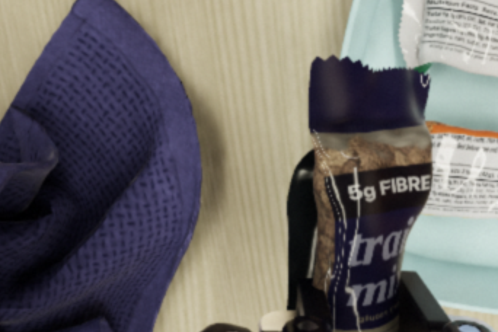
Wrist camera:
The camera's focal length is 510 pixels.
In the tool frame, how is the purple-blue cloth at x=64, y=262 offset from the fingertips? left by 11.9 cm / down by 1.2 cm / forward by 5.7 cm
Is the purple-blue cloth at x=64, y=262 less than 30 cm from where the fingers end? yes
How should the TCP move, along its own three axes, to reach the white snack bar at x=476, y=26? right by 5.4 cm / up by 8.7 cm / forward by 6.7 cm
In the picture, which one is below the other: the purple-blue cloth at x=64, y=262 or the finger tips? the finger tips
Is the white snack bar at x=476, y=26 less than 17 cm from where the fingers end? yes
